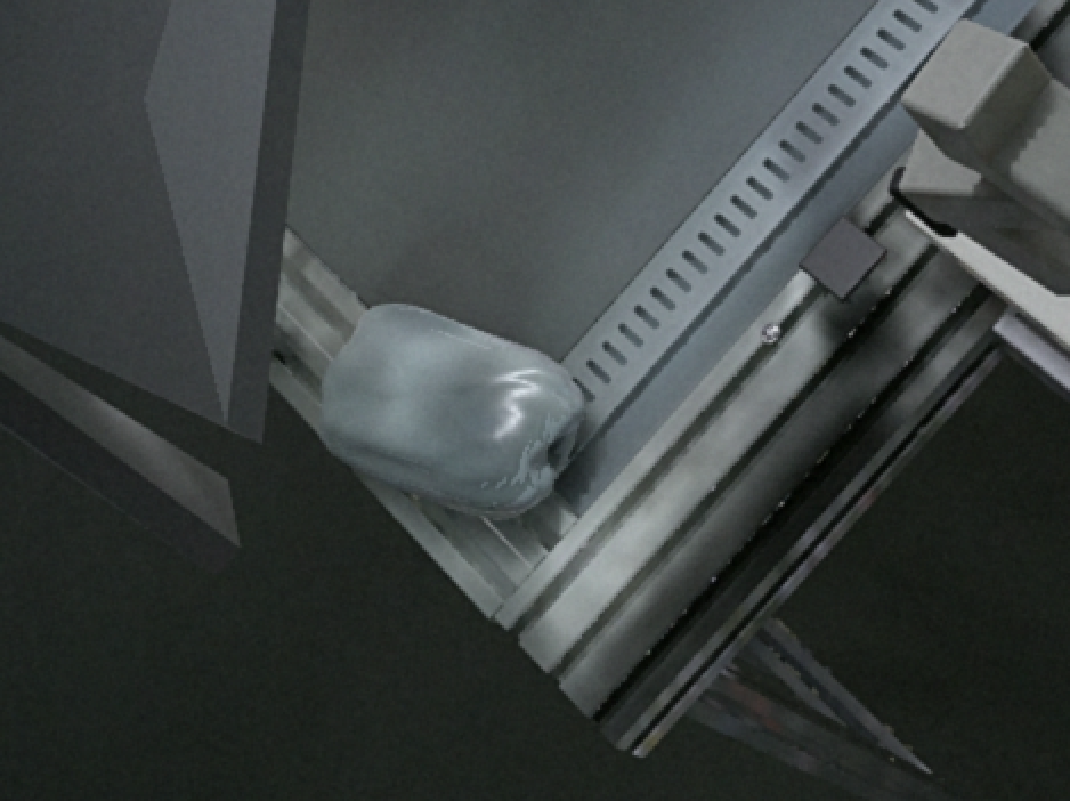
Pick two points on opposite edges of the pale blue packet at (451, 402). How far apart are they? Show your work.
True size ≈ 7.9 cm
Edges: (417, 495), (478, 330)
Apparent size = √((478 − 417)² + (495 − 330)²) = 176 px
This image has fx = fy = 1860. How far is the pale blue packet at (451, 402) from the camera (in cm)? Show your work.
Depth = focal length × true size / apparent size = 1860 × 7.9 / 176 = 83.5 cm
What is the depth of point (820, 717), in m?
1.13
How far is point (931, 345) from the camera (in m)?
0.80
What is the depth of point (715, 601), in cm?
80.6
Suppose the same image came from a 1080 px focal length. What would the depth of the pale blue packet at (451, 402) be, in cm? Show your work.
Depth = focal length × true size / apparent size = 1080 × 7.9 / 176 = 48.5 cm
